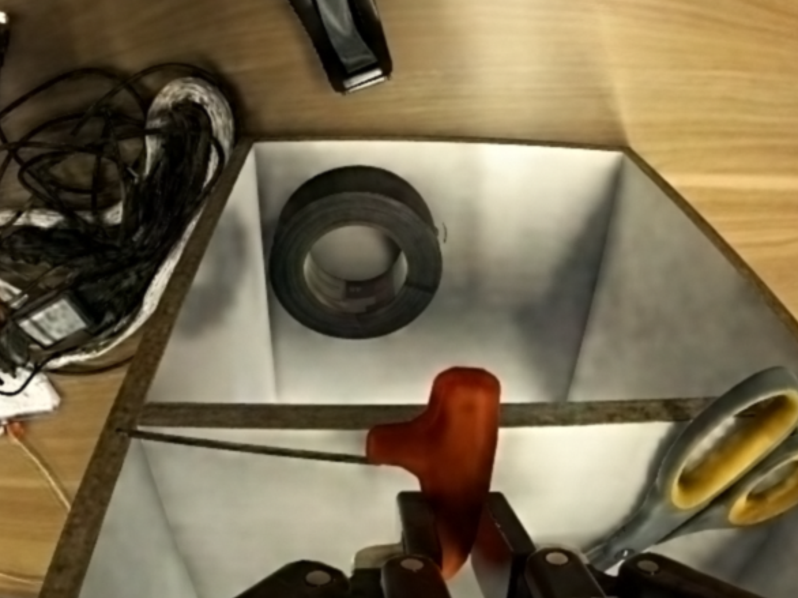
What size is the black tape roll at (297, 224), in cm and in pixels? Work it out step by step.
Physical span ≈ 13.5 cm
Opposite edges: (355, 165), (355, 339)
Span in pixels = 339 - 165 = 174 px
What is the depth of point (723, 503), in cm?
22.1
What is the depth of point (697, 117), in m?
0.44
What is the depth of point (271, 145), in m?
0.45
